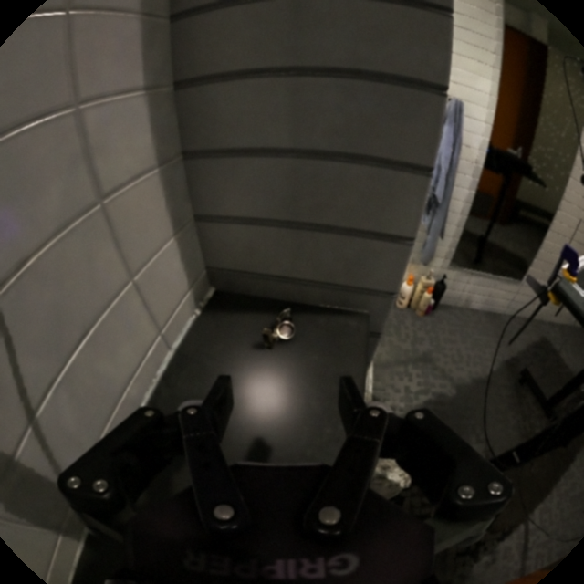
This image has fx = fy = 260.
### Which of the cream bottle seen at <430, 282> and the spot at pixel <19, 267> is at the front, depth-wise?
spot at pixel <19, 267>

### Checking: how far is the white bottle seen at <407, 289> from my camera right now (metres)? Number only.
1.471

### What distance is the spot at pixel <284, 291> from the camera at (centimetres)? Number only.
32.5

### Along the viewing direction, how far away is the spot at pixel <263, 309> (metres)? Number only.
0.324

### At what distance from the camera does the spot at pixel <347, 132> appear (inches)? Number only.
7.4

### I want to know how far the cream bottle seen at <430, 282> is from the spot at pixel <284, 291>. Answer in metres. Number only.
1.354

